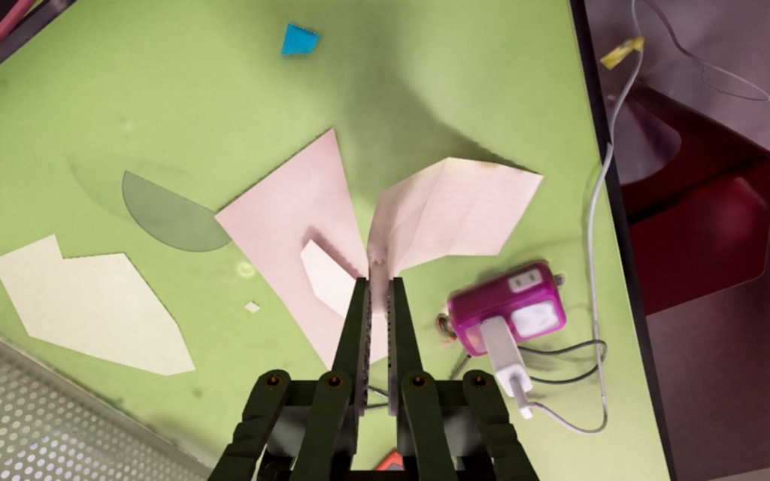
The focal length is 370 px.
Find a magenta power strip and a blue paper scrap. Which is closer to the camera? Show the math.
Magenta power strip: at (525, 306), depth ≈ 33.1 cm
Blue paper scrap: at (293, 42), depth ≈ 23.6 cm
Compare the depths: 23.6 < 33.1
Closer: blue paper scrap
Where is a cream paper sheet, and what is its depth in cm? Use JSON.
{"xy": [35, 282], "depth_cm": 35.1}
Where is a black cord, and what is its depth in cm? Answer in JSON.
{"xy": [534, 352], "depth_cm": 36.6}
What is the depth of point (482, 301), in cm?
34.2
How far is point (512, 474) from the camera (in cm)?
9.3
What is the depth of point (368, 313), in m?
0.167
